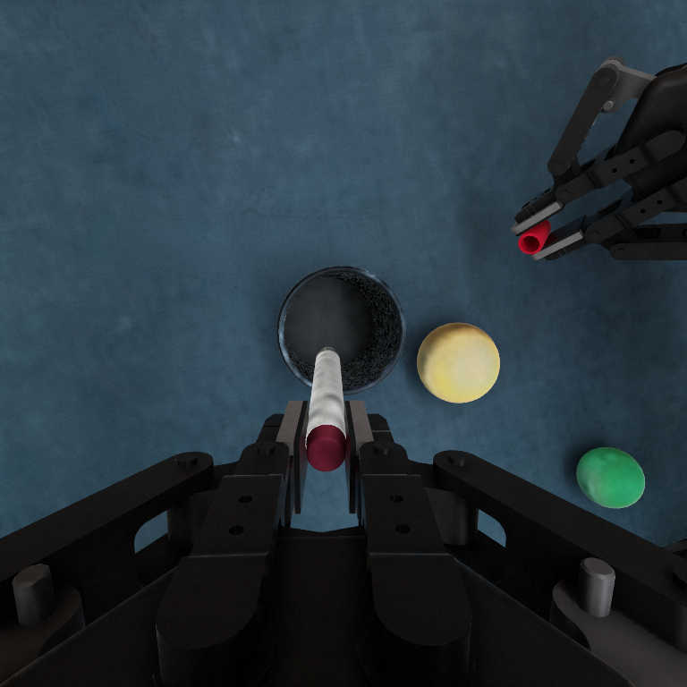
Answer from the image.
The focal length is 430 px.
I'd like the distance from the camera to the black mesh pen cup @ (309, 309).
about 14.4 inches

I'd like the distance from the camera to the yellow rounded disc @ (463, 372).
about 12.7 inches

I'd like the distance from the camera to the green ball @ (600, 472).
about 14.8 inches

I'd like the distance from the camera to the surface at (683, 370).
about 16.6 inches

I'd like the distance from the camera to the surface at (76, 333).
about 13.6 inches

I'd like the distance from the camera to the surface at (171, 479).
about 3.8 inches

